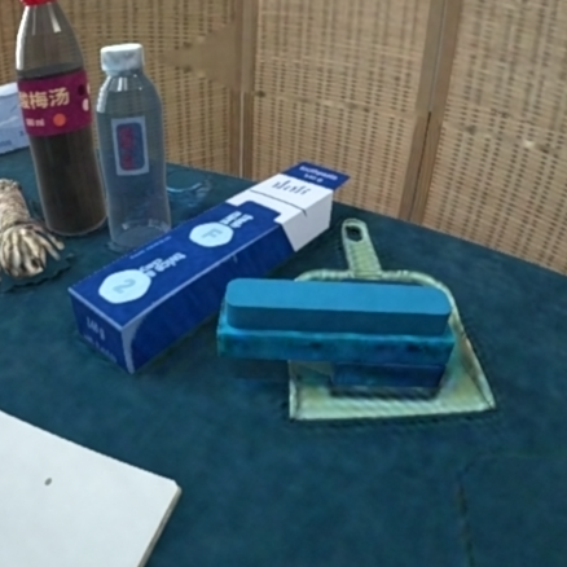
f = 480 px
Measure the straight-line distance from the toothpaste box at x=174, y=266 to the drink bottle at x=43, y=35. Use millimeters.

220 millimeters

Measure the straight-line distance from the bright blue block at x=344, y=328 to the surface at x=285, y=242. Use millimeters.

144 millimeters

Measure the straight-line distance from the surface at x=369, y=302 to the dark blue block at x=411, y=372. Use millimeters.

53 millimeters

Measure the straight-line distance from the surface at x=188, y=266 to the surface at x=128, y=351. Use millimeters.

74 millimeters

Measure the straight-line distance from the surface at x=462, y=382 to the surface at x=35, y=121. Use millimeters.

383 millimeters

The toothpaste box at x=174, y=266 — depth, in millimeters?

317 millimeters

